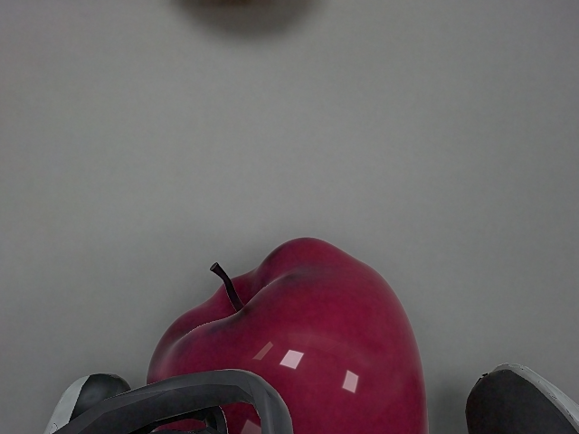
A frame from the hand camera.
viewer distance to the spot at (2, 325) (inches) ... 6
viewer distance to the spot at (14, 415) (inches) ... 6
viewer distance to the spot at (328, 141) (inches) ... 7
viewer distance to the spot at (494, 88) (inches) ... 7
